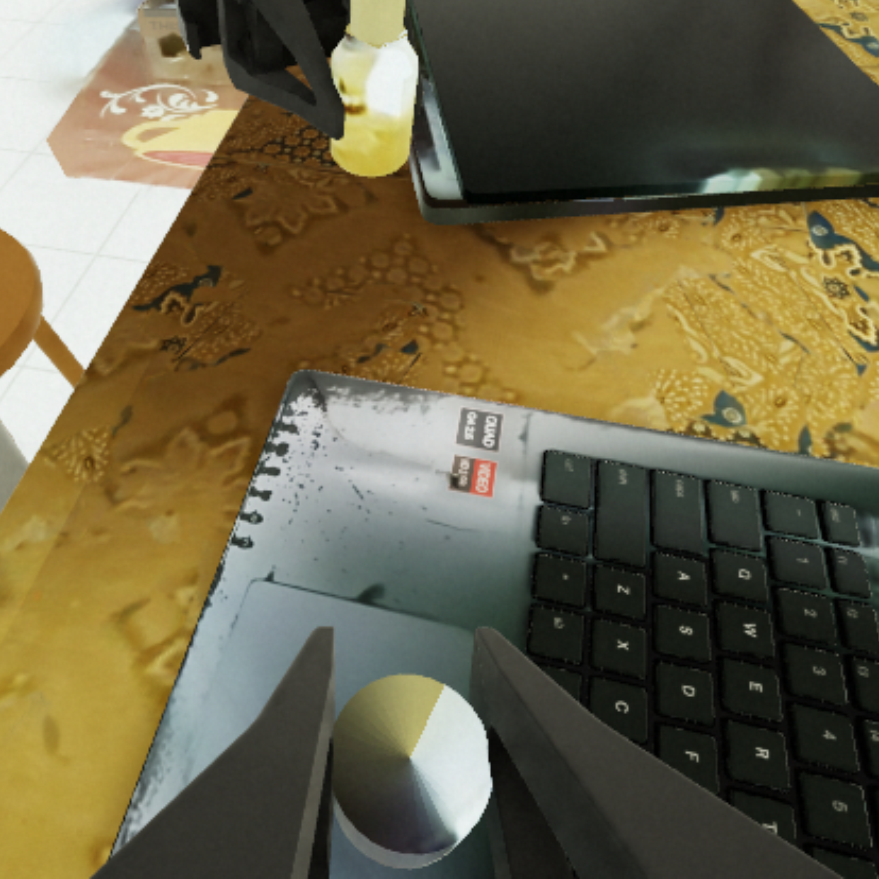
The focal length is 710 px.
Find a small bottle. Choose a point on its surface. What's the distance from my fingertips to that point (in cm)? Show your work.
Where the fingertips would meet: at (402, 658), depth ~ 11.5 cm
Small bottle: at (378, 115), depth ~ 26.3 cm
Ahead = object depth - fingertip depth = 26.3 - 11.5 = 14.8 cm
Right of the fingertips ~ 0.3 cm
Down from the fingertips ~ -15.2 cm
Distance = sqrt(ahead**2 + right**2 + down**2) = sqrt(14.8**2 + 0.3**2 + (-15.2)**2) = 21.2 cm
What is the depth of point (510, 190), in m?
0.328
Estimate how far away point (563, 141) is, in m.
0.351
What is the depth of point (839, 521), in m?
0.234
